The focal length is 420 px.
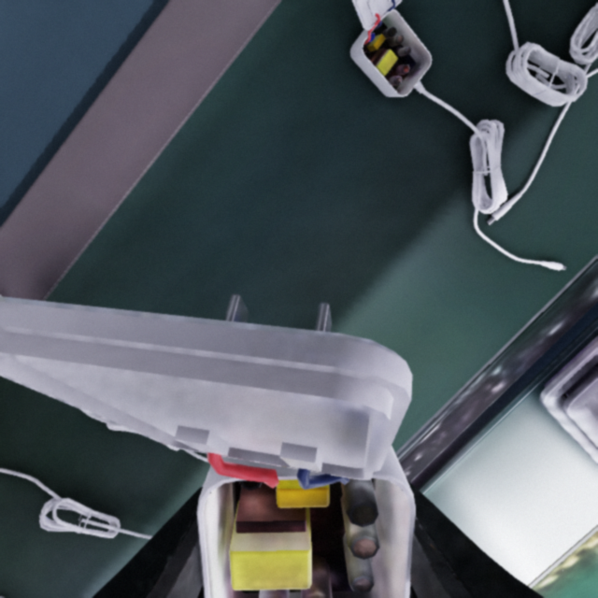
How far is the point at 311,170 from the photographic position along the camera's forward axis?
1.067ft

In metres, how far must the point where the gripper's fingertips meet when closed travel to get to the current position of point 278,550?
0.02

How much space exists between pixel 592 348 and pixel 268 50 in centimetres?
43.0

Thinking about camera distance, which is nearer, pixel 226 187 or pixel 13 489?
pixel 226 187

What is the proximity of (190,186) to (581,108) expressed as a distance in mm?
345

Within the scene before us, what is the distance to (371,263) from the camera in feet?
1.22

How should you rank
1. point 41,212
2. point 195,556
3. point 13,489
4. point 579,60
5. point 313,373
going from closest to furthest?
point 313,373
point 195,556
point 41,212
point 579,60
point 13,489

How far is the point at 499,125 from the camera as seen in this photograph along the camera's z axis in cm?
33.3

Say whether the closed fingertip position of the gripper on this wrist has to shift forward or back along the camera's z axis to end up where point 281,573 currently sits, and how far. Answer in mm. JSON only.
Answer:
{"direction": "back", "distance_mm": 18}

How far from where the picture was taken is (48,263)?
11.53 inches

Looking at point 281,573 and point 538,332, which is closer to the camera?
point 281,573

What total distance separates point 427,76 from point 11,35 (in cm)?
28.0

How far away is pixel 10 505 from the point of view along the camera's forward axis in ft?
1.23

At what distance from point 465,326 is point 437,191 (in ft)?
0.49

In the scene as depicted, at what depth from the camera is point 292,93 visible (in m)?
0.30

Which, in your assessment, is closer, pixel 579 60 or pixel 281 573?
pixel 281 573

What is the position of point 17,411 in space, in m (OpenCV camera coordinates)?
(-0.231, 0.092, 0.341)

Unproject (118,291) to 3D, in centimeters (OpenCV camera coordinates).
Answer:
(-14.1, -0.5, 32.4)

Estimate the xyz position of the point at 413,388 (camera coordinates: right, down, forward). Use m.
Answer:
(0.123, 0.096, 0.447)

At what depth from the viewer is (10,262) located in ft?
0.94

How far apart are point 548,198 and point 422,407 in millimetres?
247

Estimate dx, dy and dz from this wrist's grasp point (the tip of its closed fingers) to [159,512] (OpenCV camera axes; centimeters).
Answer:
(-14.4, 17.2, 33.2)

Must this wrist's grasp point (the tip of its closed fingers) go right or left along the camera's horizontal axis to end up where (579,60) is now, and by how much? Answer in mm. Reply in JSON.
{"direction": "right", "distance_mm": 221}

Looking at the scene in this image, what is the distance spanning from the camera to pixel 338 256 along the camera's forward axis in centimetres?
36.1

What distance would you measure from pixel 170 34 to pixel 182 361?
0.980ft

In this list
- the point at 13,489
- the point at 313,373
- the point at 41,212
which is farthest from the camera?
the point at 13,489

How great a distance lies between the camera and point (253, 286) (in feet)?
1.15
